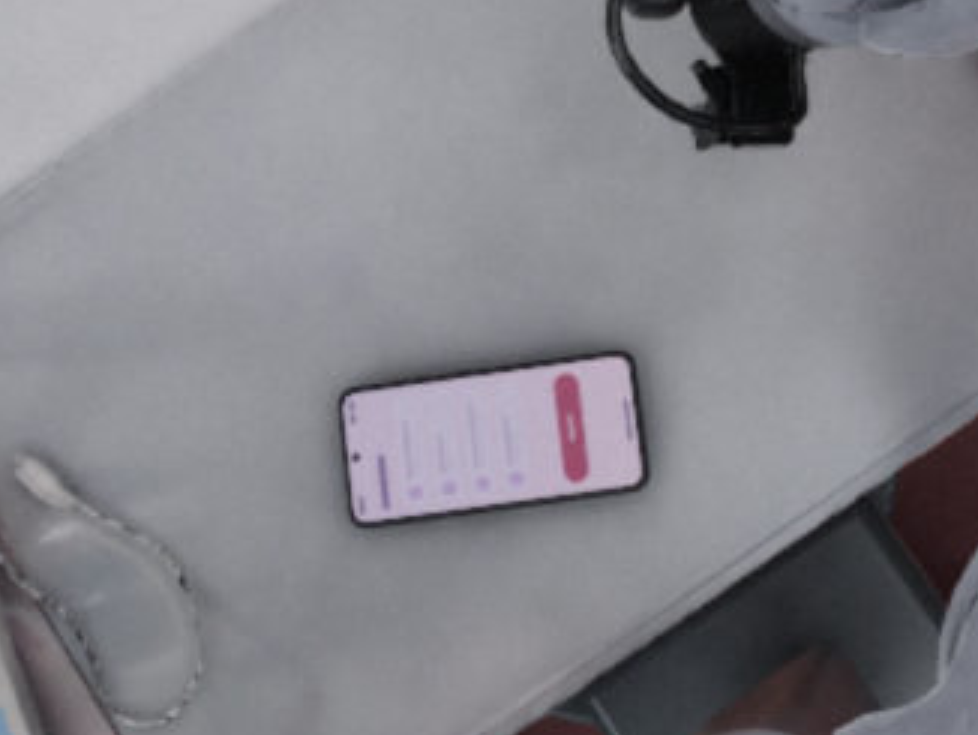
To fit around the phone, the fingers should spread 7.2 cm.
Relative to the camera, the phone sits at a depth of 108.5 cm.
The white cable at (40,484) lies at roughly 110.1 cm from the camera.
